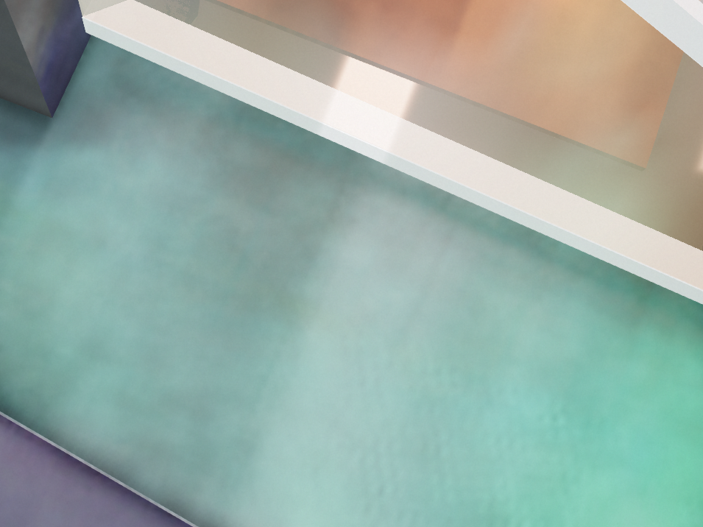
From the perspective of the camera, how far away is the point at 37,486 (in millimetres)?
180

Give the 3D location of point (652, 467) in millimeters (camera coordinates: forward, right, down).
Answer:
(222, 59, 40)

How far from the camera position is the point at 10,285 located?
214mm

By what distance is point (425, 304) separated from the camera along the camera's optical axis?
0.733ft

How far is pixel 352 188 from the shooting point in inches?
8.92

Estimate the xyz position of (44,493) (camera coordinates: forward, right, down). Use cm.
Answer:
(18.0, -5.0, 3.7)

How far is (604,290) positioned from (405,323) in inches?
1.63

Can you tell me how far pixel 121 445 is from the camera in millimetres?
210

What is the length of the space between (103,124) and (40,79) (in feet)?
0.071

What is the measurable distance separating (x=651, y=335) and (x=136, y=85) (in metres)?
0.115

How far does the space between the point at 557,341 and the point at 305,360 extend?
5.1 cm

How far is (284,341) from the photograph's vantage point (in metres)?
0.218

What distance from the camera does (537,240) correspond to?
0.751ft

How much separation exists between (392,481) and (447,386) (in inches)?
0.84

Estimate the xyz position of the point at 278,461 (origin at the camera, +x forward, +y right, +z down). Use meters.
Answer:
(0.213, -0.014, 0.038)

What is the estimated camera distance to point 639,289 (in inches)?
9.03

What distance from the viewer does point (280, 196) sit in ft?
0.737
